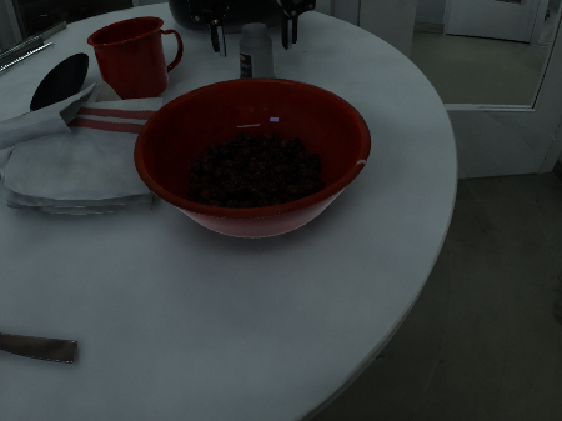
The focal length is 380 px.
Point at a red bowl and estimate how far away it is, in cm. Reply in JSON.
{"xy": [159, 169], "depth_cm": 26.3}
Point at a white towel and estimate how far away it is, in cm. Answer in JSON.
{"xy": [79, 149], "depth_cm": 27.5}
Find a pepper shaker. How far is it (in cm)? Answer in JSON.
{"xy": [250, 55], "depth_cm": 39.0}
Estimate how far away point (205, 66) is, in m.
0.474
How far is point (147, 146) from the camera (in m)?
0.257
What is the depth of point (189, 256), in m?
0.244
